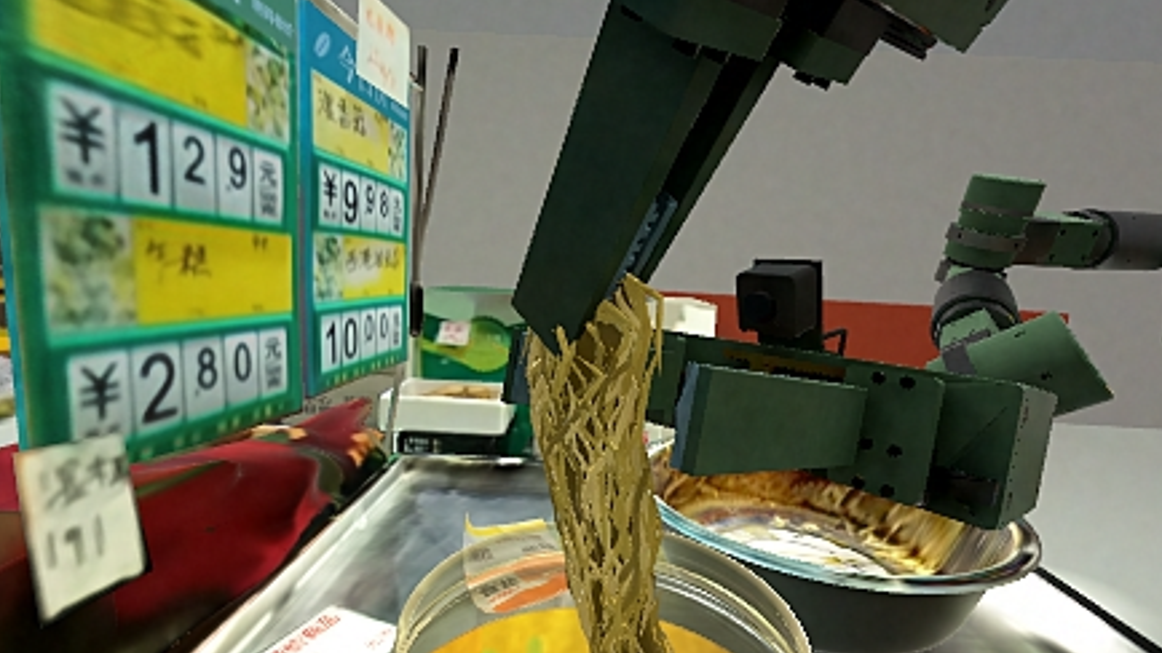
**Compute the real length of the hanging white price tag.
(A) 8.6 cm
(B) 34.1 cm
(C) 17.1 cm
(D) 4.3 cm**
A

**Of the hanging white price tag and the green price boards at (196, 169), which is a longer way from the camera?
(A) the hanging white price tag
(B) the green price boards**
B

